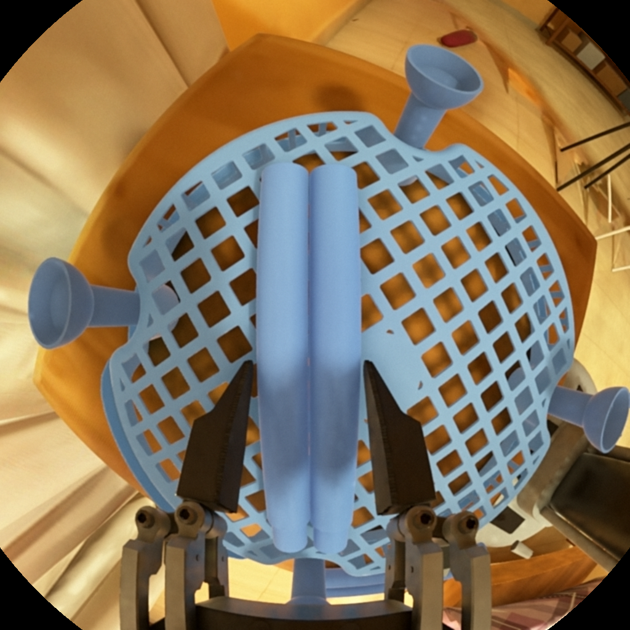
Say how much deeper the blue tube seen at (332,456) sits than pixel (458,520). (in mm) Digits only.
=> 48
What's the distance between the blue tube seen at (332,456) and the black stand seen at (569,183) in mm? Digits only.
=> 1266
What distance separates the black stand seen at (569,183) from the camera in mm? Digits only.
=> 630
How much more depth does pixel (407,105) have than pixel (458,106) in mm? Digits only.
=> 23
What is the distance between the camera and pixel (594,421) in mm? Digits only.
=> 84
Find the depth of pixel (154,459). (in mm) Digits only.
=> 118
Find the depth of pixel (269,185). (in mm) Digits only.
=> 101
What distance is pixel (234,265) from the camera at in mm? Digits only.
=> 120
